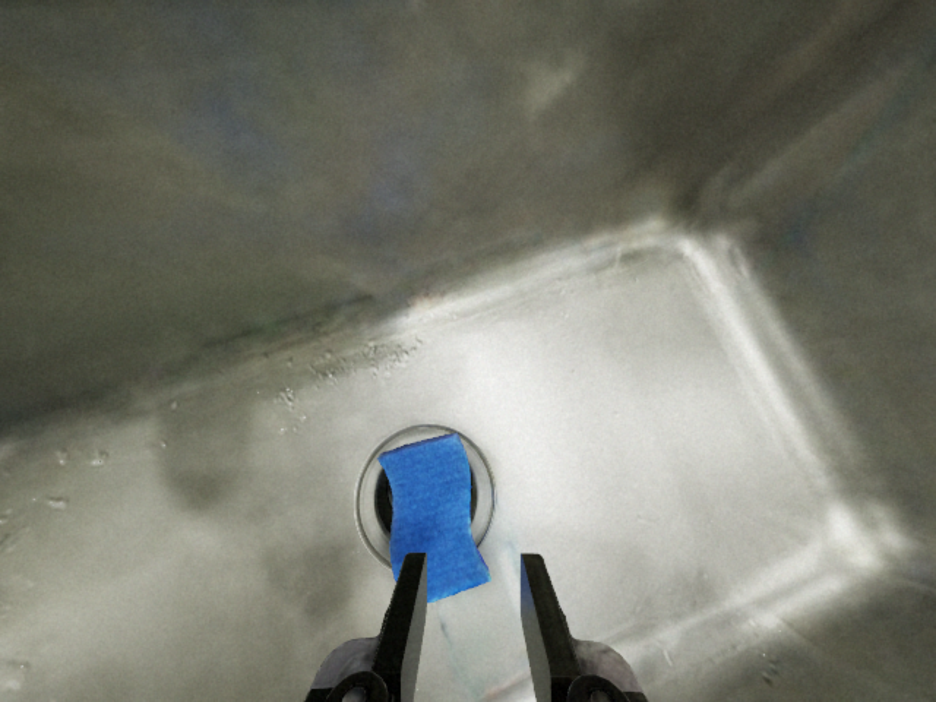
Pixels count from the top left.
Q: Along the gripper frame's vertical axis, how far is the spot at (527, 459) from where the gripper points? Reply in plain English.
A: In the gripper frame, the vertical correction needed to align with the spot at (527, 459) is 0.017m down.
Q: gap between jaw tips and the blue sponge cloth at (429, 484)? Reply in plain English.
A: Measured at the fingertips, my distance to the blue sponge cloth is 0.137m.
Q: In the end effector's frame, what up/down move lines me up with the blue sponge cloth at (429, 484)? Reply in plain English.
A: The gripper's vertical error to the blue sponge cloth at (429, 484), expressed in its own frame, is 0.028m down.
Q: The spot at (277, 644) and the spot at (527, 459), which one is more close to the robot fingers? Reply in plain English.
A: Comparing the spot at (277, 644) with the spot at (527, 459), the fingertips are nearer to the spot at (527, 459).
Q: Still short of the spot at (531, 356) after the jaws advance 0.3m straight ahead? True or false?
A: false
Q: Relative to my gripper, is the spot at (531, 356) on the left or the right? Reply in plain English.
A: To bring the tool in line with the spot at (531, 356), nudge it right.
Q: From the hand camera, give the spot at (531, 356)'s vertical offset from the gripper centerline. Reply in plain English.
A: In the tool frame, the up-or-down offset from the tool line to the spot at (531, 356) is 0.076m up.
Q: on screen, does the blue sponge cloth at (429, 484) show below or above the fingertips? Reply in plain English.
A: The blue sponge cloth at (429, 484) appears above the fingertips in the photo.
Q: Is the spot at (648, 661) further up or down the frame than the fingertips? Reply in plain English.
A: In the frame, the spot at (648, 661) appears further down.
